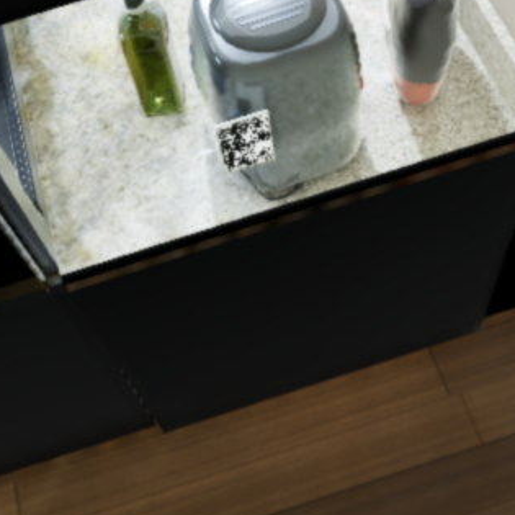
Q: How far should the jaws open to grab the dark green bottle located at x=136, y=33 (m)? Answer in JSON.
A: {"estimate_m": 0.09}
